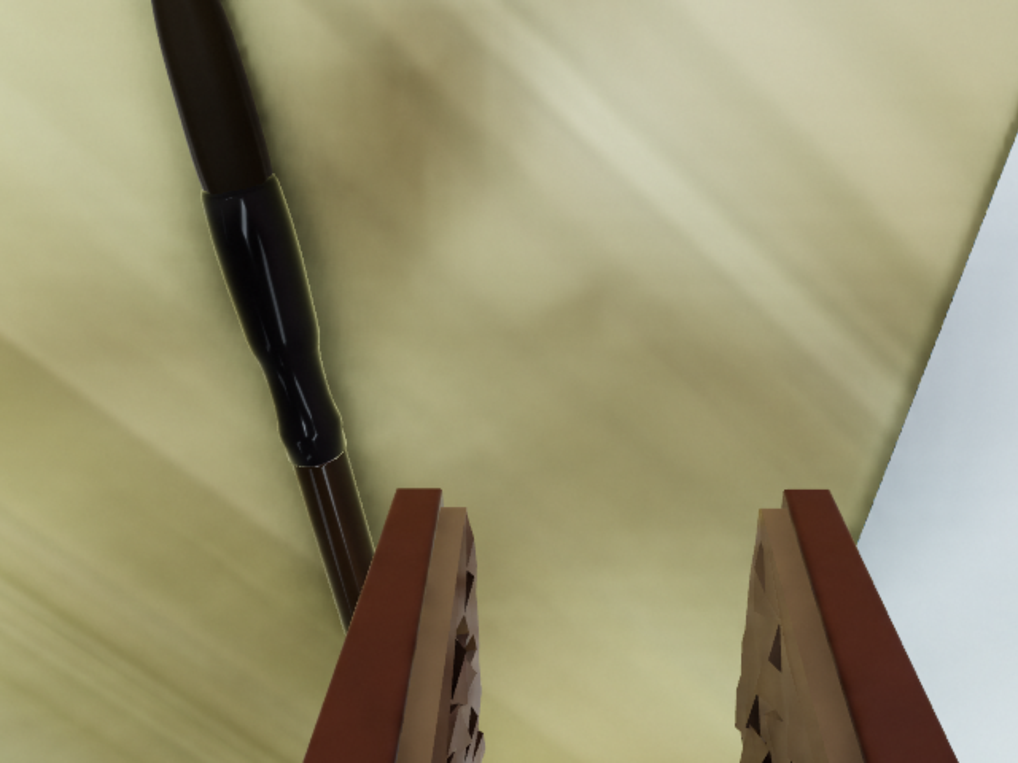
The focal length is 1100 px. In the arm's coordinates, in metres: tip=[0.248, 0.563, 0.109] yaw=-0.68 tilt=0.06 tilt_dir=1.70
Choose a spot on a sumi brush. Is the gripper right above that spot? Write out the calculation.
Sumi brush: pixel (229, 132)
Where the gripper would land: (612, 305)
Offset right in the picture ~ -0.045 m
Offset up in the picture ~ 0.025 m
Picture right, in the arm's axes = (cos(yaw), sin(yaw)) = (cos(-0.68), sin(-0.68)) = (0.778, -0.629)
Picture up, in the arm's axes = (-sin(yaw), cos(yaw)) = (0.629, 0.778)
Move = offset right * picture right + offset up * picture up = -0.045 * (0.778, -0.629) + 0.025 * (0.629, 0.778) = (-0.019, 0.048) m
Goal = tip + move = (0.248, 0.563) + (-0.019, 0.048) = (0.229, 0.611) m
Length of the move = sqrt((-0.019)**2 + 0.048**2) = 0.052 m
Lined up (within 0.02 m)? 0.052 >= 0.02, so no
